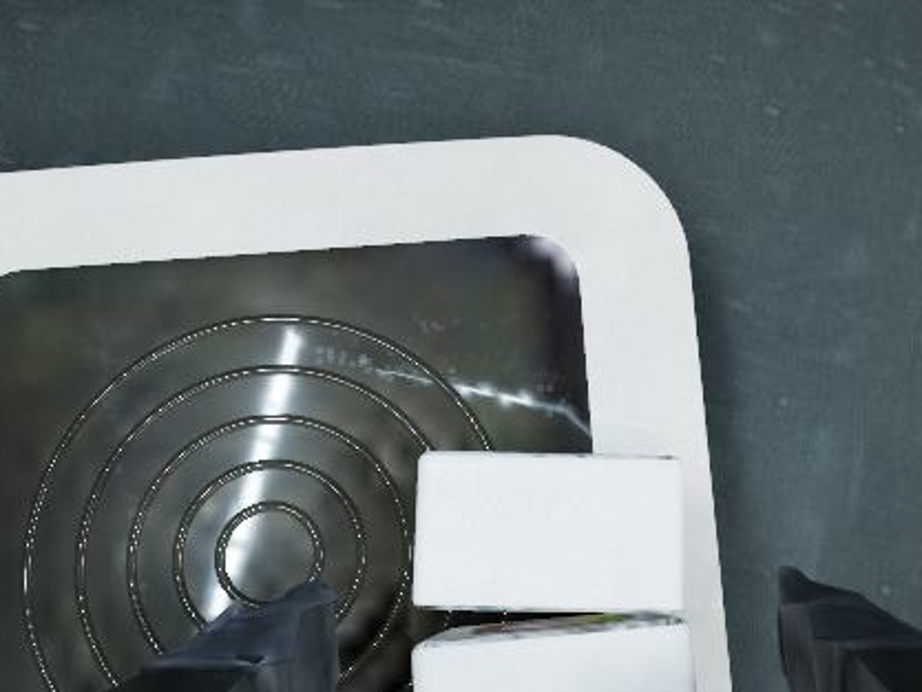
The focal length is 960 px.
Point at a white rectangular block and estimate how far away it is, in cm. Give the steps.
Position in the image: (593, 542)
Edge pixels: (416, 530), (683, 534)
Size in pixels = sqrt((683 - 416)**2 + (534 - 530)**2) = 267 px
Real size ~ 3.6 cm
Distance from the camera = focal length * real size / size in pixels = 960 * 3.6 / 267 = 12.9 cm
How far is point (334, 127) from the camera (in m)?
0.217
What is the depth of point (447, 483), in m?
0.132
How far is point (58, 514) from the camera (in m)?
0.169
